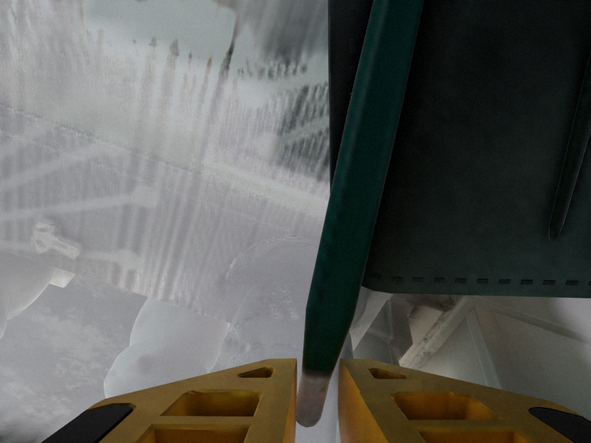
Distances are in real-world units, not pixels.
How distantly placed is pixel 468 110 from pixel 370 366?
0.145ft

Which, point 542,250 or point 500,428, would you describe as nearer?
point 500,428

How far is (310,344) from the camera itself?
7.7cm

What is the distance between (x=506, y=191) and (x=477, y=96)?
1.6cm

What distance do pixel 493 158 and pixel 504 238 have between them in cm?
1.5

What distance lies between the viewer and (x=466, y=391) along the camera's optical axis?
0.06 meters

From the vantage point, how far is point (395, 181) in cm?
7.1

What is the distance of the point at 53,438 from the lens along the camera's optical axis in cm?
4.7

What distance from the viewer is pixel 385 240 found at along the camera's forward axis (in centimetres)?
7.6

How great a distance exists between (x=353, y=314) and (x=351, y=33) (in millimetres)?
44

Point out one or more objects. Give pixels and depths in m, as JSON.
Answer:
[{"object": "thin dark pick", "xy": [580, 141], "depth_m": 0.063}]

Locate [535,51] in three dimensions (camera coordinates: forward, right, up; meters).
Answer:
(0.060, 0.032, 0.023)

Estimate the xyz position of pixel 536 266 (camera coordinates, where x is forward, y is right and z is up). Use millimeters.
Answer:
(76, 41, -8)

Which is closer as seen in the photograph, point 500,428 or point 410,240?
point 500,428

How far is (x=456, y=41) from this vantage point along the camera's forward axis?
2.36 inches

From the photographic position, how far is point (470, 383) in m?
0.07

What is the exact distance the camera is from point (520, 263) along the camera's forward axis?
0.08 meters
